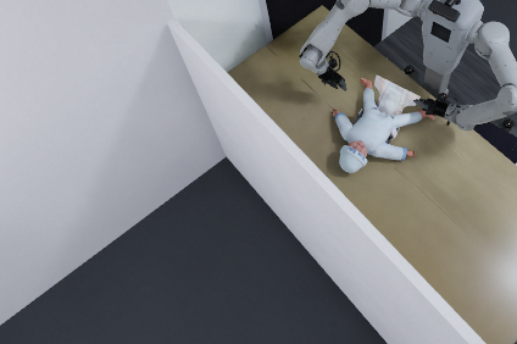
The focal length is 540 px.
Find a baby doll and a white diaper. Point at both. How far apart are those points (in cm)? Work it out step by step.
Baby doll: at (362, 137), depth ≈ 249.1 cm
White diaper: at (390, 96), depth ≈ 257.8 cm
Difference in the image plane ≈ 24.7 cm
Depth difference = 257.8 - 249.1 = 8.7 cm
Straight-line distance = sqrt(difference in the image plane^2 + depth difference^2) = sqrt(24.7^2 + 8.7^2) = 26.2 cm
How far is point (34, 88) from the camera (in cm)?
214.4
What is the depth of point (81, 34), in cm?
210.6
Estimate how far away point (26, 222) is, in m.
2.688
